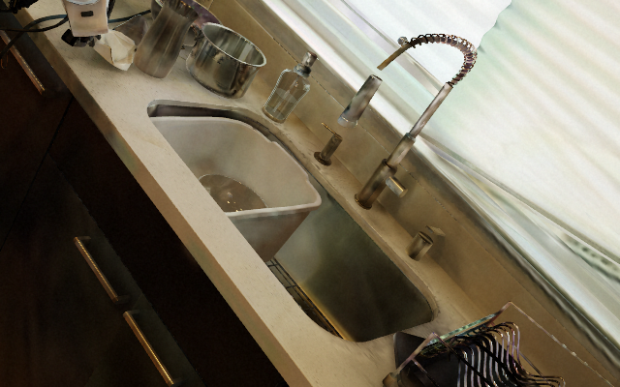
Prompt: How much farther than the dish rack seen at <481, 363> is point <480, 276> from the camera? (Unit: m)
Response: ~0.25 metres

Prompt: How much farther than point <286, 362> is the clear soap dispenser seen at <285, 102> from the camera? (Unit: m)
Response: ~0.64 metres

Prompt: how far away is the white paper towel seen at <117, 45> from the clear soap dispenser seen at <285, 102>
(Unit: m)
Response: ~0.41 metres

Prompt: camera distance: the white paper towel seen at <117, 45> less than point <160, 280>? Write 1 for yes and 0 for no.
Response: 0

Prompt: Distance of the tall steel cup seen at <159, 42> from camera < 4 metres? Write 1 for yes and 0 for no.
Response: 1

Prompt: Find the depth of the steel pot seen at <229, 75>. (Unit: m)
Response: ~1.70 metres

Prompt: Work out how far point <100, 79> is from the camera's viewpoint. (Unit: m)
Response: ~1.48 metres

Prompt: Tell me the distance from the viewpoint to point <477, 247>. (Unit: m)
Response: ~1.60 metres

